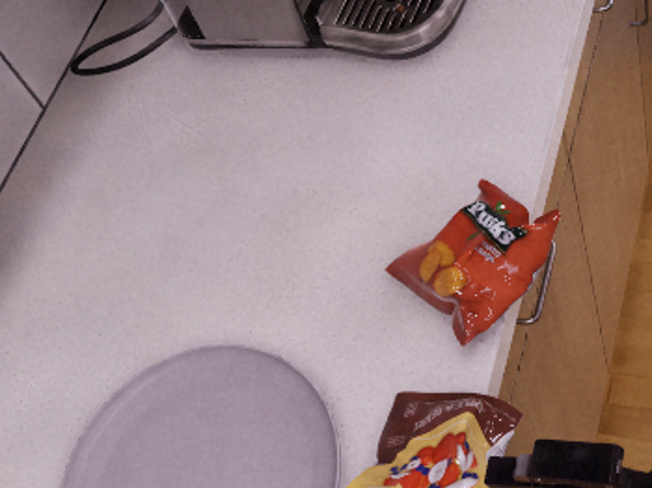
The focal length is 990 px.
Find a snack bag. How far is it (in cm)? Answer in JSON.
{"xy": [420, 427], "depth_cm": 80.2}
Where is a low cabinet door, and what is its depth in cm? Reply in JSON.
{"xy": [615, 105], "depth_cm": 143.0}
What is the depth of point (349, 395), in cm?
86.9
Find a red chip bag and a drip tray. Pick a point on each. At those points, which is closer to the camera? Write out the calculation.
Red chip bag: pixel (485, 276), depth ≈ 83.6 cm
Drip tray: pixel (440, 23), depth ≈ 103.0 cm
Compare the depths: 83.6 < 103.0
Answer: red chip bag
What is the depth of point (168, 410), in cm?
91.6
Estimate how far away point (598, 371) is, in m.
1.532
